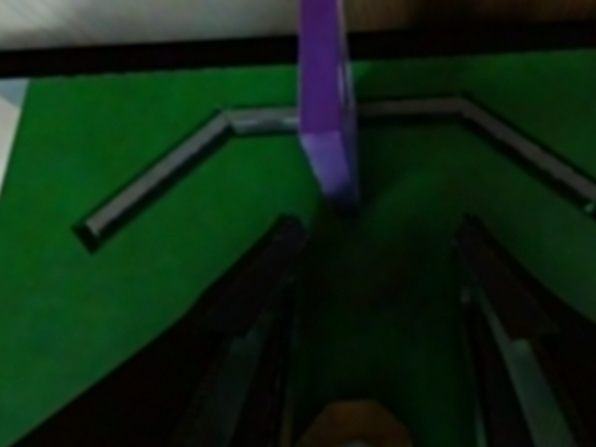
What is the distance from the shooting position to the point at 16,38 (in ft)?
0.44

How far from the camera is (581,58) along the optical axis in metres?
0.11

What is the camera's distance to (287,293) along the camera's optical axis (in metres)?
0.10

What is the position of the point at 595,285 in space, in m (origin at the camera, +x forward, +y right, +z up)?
(0.095, 0.067, -0.013)

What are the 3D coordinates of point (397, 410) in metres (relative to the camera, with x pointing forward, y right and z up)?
(0.099, 0.022, -0.036)

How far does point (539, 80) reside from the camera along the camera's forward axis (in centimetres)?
10.7

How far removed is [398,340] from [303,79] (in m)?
0.06

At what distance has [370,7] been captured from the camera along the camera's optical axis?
0.11 metres

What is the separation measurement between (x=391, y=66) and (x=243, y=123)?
0.137ft

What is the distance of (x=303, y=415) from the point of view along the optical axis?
0.337 ft

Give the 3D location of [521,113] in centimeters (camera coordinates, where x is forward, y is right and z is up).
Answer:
(10.6, 5.8, 2.9)

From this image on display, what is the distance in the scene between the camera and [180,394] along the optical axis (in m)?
0.05

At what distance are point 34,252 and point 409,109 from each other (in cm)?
9.4

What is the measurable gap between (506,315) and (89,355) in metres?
0.09

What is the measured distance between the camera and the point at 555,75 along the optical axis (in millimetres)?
107

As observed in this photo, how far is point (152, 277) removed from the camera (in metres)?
0.12
